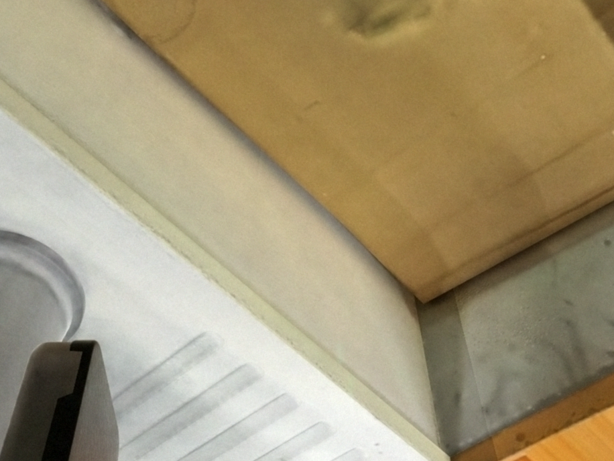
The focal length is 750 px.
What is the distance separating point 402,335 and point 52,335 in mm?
167

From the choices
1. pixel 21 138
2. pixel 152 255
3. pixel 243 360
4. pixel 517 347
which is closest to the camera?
pixel 21 138

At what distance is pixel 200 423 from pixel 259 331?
48 millimetres

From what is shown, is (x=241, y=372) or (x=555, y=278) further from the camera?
(x=555, y=278)

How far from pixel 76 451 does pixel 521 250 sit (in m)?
0.288

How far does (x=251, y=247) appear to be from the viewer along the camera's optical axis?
0.874 feet

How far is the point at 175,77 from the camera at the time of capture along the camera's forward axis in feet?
0.983

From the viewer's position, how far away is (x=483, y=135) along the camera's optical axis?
303mm

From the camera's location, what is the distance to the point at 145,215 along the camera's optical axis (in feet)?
0.710

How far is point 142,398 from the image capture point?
252mm

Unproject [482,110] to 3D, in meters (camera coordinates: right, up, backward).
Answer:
(0.067, 0.046, -0.297)

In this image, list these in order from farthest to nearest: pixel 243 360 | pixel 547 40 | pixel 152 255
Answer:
pixel 547 40, pixel 243 360, pixel 152 255

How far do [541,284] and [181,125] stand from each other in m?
0.159

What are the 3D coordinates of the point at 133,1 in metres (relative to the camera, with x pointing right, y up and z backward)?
(-0.064, 0.085, -0.278)

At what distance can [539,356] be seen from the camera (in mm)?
289

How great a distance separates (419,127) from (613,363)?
0.113m

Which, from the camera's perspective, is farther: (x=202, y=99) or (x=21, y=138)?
(x=202, y=99)

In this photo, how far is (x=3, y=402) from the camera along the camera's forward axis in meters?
0.180

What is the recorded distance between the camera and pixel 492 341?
312 mm

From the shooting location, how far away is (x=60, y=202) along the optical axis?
20.7cm

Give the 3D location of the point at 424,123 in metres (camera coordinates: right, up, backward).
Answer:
(0.046, 0.042, -0.302)

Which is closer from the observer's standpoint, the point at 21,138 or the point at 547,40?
the point at 21,138

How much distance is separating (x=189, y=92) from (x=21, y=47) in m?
0.087
